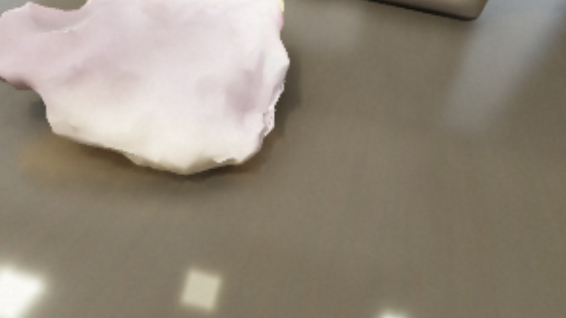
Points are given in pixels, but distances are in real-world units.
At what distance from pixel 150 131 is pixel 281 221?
1.22 inches

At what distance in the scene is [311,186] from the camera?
0.278 ft

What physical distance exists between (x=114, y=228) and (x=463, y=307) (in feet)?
0.214

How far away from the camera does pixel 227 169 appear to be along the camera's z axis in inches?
3.38

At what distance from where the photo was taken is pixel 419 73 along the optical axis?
0.133 meters

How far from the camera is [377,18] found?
16.8 centimetres

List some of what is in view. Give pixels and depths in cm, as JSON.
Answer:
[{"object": "crumpled tissue", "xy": [98, 68], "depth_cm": 7.5}]

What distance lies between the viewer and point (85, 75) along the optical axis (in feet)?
0.244

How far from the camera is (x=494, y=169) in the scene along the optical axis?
0.319 feet

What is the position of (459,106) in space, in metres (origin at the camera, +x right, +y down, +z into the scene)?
(0.058, -0.017, 0.119)

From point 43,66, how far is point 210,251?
0.047m

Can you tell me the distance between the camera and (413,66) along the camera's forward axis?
137 millimetres

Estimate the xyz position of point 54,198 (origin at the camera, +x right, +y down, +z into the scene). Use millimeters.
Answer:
(-43, 8, 75)

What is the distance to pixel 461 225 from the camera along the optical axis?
81mm

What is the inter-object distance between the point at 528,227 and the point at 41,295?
9.7cm
